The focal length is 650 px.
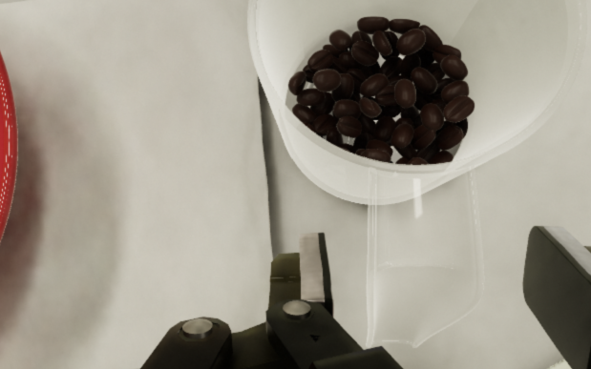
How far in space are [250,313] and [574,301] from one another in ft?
0.36

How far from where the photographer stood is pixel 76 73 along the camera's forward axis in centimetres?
24.2

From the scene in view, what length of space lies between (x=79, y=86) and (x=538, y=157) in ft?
0.56

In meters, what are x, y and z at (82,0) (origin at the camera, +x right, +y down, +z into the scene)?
(-0.081, -0.070, 0.246)

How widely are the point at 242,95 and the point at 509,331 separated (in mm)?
127

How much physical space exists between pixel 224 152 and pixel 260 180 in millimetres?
17

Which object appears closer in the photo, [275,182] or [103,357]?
[103,357]

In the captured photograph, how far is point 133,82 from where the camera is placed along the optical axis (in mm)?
241

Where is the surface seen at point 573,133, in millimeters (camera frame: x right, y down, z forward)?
(101, -19, 246)

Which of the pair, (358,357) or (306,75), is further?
(306,75)

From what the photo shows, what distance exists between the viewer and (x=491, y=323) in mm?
233

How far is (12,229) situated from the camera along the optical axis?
0.23 metres

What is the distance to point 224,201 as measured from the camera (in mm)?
231

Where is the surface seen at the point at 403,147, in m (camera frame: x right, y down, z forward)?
(0.037, -0.013, 0.231)

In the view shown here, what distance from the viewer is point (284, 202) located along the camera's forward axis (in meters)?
0.24

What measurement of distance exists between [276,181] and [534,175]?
0.306 feet

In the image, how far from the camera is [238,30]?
0.803 feet

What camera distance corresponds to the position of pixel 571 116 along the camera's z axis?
248mm

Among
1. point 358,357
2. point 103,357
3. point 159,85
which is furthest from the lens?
point 159,85

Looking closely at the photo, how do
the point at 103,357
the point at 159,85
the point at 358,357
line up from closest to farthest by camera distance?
the point at 358,357, the point at 103,357, the point at 159,85

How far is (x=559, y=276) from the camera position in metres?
0.15

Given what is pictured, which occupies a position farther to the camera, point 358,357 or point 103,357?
point 103,357

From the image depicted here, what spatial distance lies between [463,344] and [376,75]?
0.10 metres
